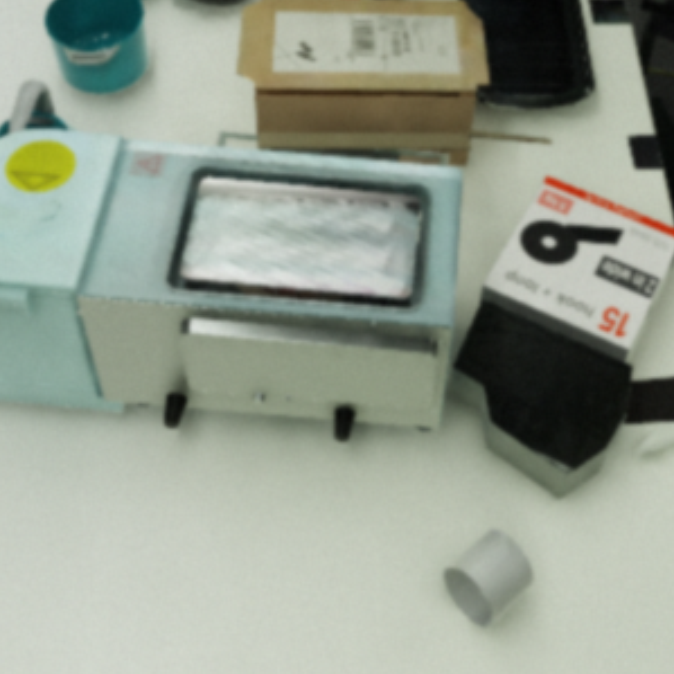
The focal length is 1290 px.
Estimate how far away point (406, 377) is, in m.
1.116
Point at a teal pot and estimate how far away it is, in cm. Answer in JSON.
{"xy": [107, 50], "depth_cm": 143.4}
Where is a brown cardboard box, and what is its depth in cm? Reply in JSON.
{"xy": [346, 57], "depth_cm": 139.2}
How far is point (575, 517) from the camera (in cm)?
119.3
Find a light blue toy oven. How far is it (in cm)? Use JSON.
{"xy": [39, 291], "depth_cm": 108.3}
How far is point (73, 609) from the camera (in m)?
1.111
